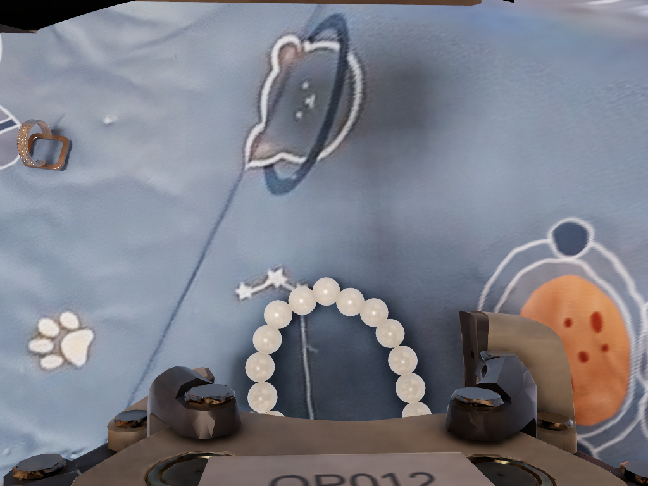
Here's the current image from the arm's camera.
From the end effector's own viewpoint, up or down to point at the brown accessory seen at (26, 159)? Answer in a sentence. To be aimed dead at the brown accessory seen at (26, 159), I should move in my camera view up.
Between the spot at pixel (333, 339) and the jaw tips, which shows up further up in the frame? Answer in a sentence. In the frame, the spot at pixel (333, 339) appears further up.
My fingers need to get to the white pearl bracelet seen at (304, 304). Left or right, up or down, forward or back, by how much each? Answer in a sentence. Relative to the gripper's fingertips, the white pearl bracelet seen at (304, 304) is positioned 0.010 m left, 0.028 m up and 0.010 m forward.
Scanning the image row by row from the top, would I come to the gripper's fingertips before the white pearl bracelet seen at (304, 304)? Nope.
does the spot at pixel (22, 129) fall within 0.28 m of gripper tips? Yep
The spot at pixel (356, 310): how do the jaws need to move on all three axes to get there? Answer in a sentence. To land the fingertips on the spot at pixel (356, 310), translate the gripper 0.008 m right, 0.026 m up and 0.011 m forward.
